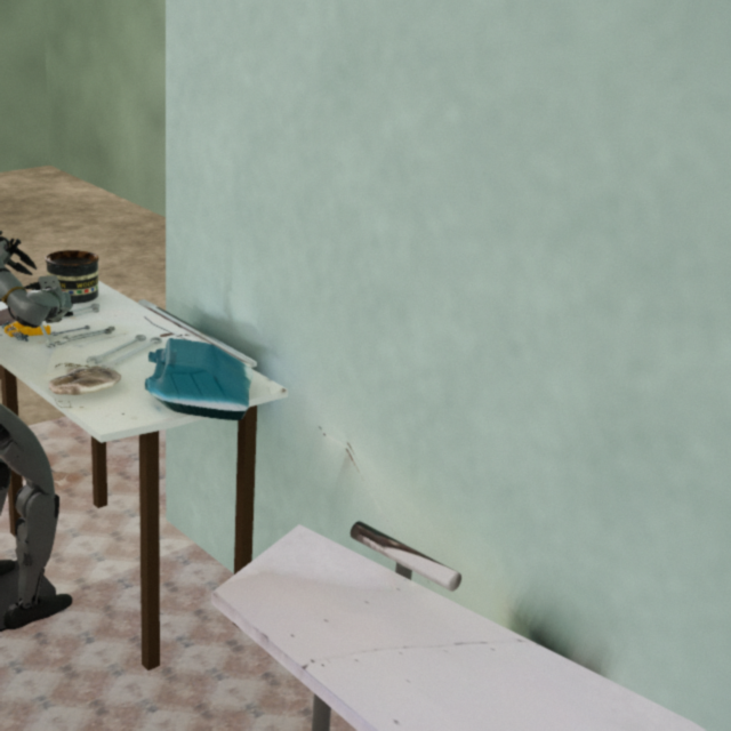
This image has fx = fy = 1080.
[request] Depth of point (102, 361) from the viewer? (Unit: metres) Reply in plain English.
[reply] It's roughly 2.81 m from the lens.
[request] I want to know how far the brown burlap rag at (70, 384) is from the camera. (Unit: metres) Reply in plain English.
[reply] It's roughly 2.58 m from the lens.
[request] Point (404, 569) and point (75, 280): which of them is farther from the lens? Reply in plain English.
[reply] Point (75, 280), it's more distant.
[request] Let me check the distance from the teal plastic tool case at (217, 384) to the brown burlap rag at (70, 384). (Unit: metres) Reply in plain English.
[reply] They're about 0.36 m apart.
